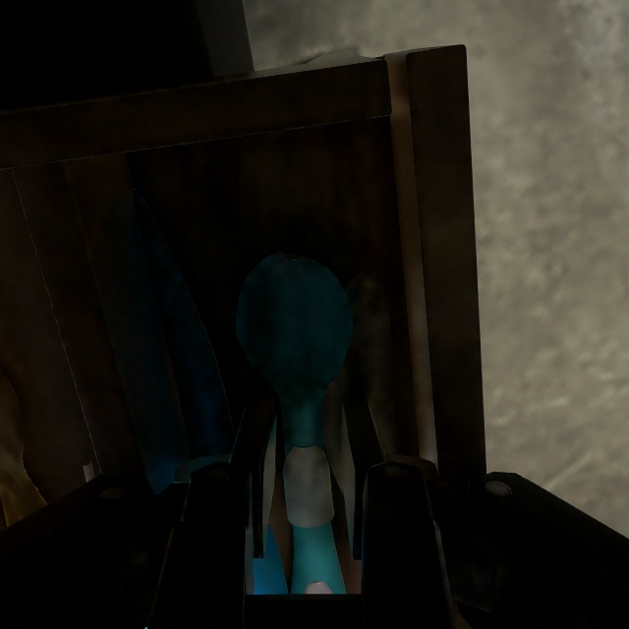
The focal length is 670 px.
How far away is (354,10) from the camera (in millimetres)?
778

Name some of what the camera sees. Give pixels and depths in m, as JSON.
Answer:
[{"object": "turquoise baby spoon", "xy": [311, 312], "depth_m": 0.164}, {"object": "blue plastic utensil", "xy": [182, 323], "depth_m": 0.160}]

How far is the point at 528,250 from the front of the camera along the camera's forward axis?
87.0cm

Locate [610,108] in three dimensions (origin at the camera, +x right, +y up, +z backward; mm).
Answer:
(358, 249, -812)

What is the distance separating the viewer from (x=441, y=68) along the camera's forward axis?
10.9cm

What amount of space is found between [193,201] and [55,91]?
3.9 centimetres

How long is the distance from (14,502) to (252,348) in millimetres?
83

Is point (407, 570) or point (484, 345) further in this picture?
point (484, 345)

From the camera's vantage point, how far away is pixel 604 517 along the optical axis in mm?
1003

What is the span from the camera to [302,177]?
156mm

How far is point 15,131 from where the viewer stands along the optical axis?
0.372ft

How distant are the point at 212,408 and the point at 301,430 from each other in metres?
0.02

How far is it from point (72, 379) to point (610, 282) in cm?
84.2

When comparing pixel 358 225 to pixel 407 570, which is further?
pixel 358 225

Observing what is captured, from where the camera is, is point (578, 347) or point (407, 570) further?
point (578, 347)

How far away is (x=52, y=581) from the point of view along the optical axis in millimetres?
118

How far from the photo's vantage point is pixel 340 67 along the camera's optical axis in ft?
0.36

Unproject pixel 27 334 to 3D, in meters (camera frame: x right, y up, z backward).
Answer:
(-0.073, -0.005, -0.171)
